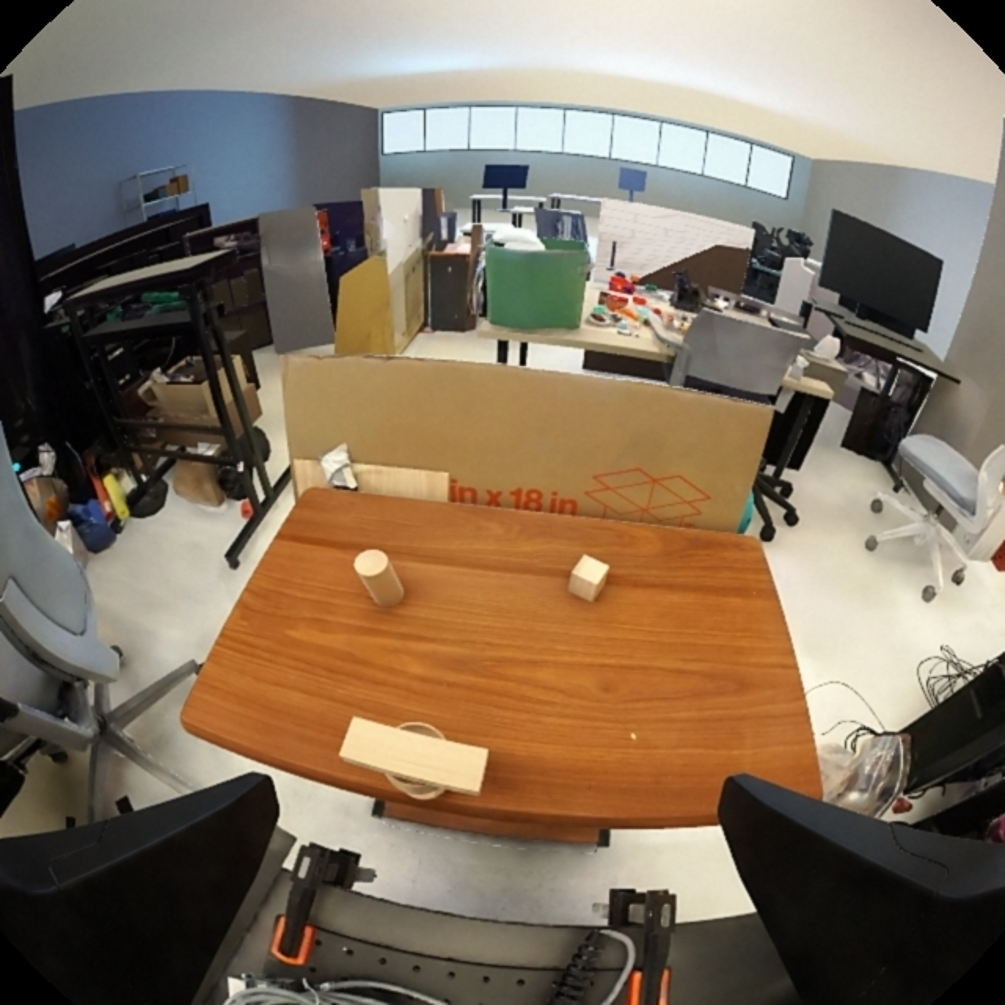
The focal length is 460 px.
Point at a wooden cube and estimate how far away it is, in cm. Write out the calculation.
Position in the image: (586, 575)
Edge pixels: (579, 596), (597, 560)
Span in pixels = √((597 - 579)² + (596 - 560)²) = 40 px
Real span ≈ 4.0 cm
Depth = focal length · real span / span in pixels = 460 · 4.0 / 40 = 46.0 cm
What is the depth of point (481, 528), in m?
0.518
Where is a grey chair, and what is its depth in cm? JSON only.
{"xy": [743, 368], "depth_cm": 128.4}
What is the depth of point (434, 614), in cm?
42.8
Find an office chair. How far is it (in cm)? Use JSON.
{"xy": [980, 507], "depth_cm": 99.0}
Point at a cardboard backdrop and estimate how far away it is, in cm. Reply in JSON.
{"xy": [581, 473], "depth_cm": 53.1}
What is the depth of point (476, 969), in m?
0.204
